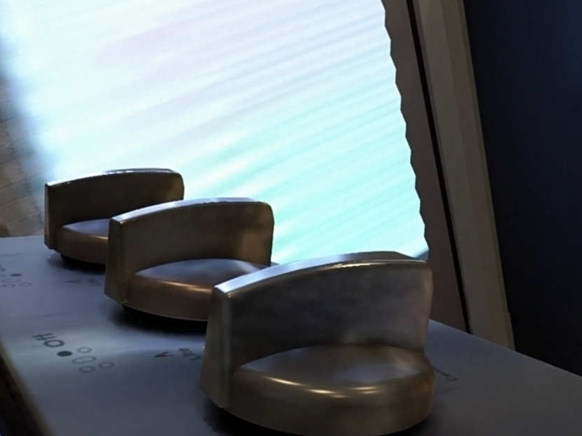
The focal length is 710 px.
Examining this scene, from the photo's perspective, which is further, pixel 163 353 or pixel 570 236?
pixel 570 236

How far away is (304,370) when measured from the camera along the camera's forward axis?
0.14m

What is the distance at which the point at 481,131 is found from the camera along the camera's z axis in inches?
57.13

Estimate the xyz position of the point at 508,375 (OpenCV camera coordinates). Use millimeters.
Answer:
(59, 43, 193)

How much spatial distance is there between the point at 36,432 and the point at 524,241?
4.703 feet

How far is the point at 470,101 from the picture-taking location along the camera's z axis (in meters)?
1.42

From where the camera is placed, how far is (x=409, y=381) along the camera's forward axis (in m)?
0.15

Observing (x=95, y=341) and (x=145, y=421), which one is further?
(x=95, y=341)

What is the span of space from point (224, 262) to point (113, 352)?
45mm

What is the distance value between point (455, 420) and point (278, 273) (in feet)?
0.18

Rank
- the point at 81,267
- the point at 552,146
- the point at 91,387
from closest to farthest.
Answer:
the point at 91,387 < the point at 81,267 < the point at 552,146

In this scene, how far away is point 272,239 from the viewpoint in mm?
230

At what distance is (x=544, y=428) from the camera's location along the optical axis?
16.4cm

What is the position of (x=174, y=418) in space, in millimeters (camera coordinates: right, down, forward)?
(-26, 44, 156)

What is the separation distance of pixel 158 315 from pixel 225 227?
0.113ft

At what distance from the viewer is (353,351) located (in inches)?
6.11

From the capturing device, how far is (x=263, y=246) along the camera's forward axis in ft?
0.75
